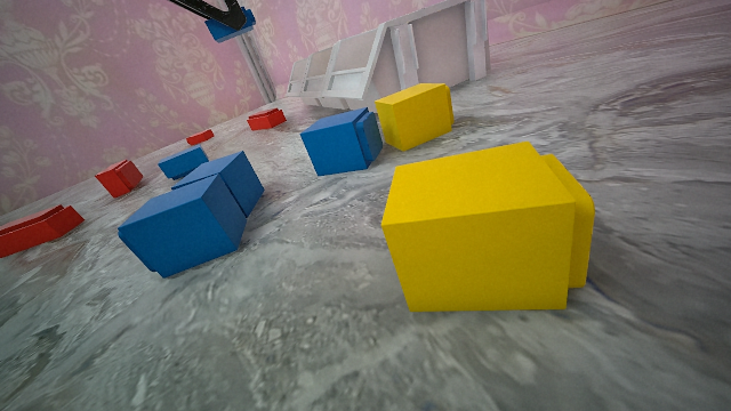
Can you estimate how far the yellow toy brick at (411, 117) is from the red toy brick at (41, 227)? roughly 35.0 centimeters
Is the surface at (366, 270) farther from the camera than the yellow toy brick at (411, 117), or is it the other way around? the yellow toy brick at (411, 117)
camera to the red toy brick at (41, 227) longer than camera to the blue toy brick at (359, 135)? yes
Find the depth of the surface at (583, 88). roughly 18.8 centimeters
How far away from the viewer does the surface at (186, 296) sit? roughly 12.1 centimeters
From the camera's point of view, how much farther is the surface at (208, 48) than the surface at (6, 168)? roughly 25.4 centimeters
